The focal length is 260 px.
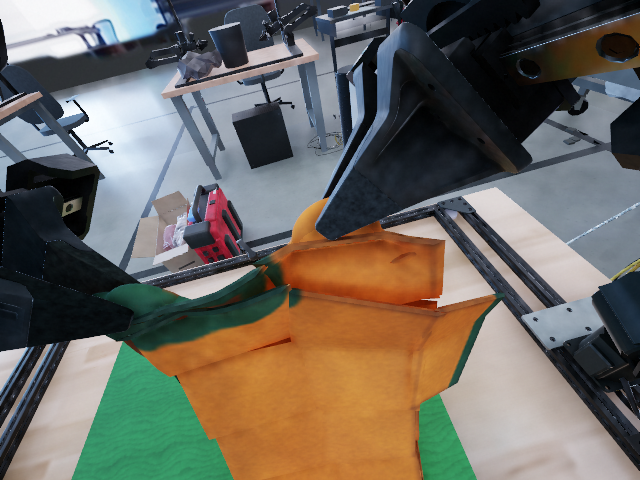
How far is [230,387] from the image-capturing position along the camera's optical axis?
18.9 centimetres

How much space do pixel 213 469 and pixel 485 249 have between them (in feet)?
1.876

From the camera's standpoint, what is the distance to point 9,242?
0.418 feet

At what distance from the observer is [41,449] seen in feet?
1.380

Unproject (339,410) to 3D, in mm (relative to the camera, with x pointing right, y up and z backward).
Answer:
(16, -140, -215)

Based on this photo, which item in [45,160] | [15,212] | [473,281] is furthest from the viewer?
[473,281]

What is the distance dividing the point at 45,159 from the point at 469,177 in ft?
0.757

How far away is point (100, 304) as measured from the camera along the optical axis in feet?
0.395

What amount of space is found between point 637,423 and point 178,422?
1.896 ft

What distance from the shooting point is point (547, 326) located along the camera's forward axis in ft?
1.293

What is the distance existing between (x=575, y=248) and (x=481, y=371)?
1.519m

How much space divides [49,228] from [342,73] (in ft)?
4.415

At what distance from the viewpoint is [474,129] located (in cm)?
8.1

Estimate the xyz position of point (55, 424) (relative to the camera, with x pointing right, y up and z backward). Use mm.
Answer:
(-448, -312, -444)

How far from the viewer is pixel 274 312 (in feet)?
0.486

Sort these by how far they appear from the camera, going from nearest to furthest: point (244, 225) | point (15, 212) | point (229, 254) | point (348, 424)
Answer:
1. point (15, 212)
2. point (348, 424)
3. point (229, 254)
4. point (244, 225)

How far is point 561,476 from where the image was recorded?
0.305 metres

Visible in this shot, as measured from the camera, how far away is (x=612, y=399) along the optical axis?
344 millimetres

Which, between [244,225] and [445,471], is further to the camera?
[244,225]

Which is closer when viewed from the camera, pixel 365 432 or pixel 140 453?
pixel 365 432

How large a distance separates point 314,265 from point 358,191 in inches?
2.14

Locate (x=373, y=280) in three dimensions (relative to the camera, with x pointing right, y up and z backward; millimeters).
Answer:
(31, -23, -152)

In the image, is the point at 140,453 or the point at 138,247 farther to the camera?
the point at 138,247
